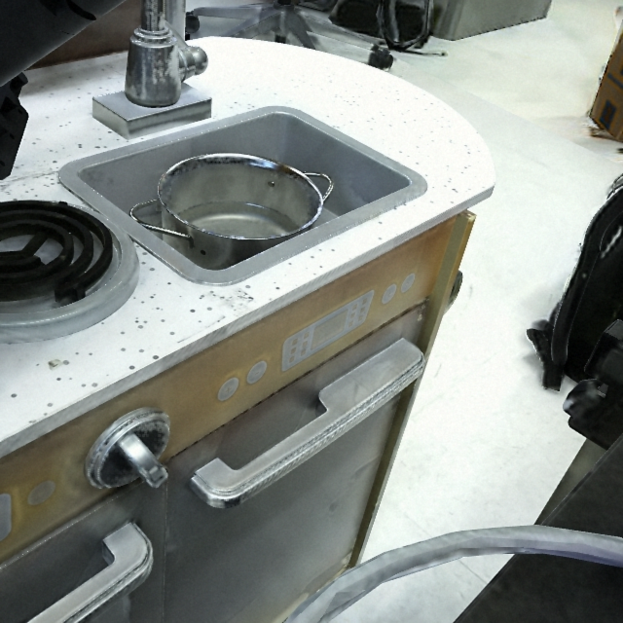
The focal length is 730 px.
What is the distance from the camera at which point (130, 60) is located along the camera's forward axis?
0.593 metres

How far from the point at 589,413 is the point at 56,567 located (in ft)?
1.043

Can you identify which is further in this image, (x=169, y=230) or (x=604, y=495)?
(x=169, y=230)

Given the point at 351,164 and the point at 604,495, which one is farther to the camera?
the point at 351,164

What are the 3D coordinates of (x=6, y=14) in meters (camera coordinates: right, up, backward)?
(-0.094, 0.092, -0.225)

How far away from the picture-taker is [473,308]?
4.770 feet

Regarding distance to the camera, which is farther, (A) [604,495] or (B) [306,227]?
(B) [306,227]

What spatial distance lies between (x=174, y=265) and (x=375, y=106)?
345 millimetres

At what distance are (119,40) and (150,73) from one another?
170 mm

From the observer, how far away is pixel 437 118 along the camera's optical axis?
72.5cm

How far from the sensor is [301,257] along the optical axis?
19.71 inches

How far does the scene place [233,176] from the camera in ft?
2.046

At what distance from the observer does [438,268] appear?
63.9 cm

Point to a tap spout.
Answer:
[151,16]

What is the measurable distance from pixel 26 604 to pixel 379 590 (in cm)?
59.8

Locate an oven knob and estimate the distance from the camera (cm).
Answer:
[124, 460], 41.1 cm

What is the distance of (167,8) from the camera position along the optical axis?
0.720 metres

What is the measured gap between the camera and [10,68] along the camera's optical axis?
9.66 inches

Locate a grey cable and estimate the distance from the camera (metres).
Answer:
(419, 556), 0.134 metres

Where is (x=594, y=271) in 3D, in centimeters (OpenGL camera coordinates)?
(49.9, 7.1, -128.4)
